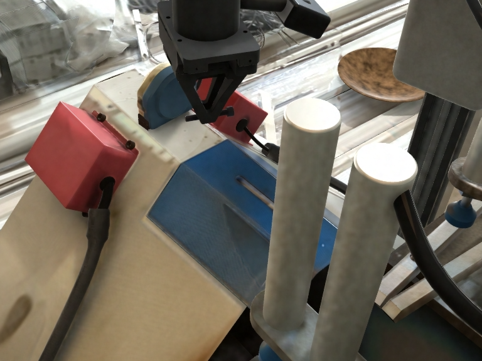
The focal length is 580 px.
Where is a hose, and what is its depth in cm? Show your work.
Pixel: (454, 297)
Edges: (396, 198), (475, 331)
Span in the image = sqrt((475 - 396)**2 + (331 - 198)**2) = 155 px
Actual span ~ 6.2 cm
Depth = focal length * actual span / span in the image = 580 * 6.2 / 155 = 23.2 cm
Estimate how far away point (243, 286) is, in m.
0.522
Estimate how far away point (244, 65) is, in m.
0.477
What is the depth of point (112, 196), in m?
0.611
